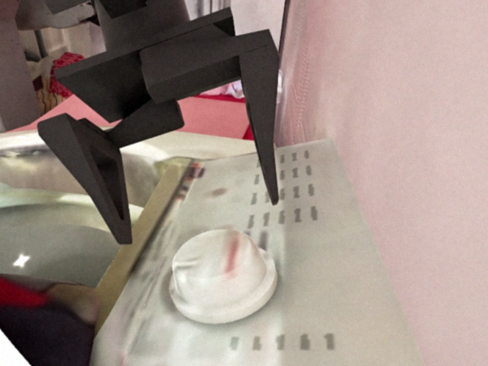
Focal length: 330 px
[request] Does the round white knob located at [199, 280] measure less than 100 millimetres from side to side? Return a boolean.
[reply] True
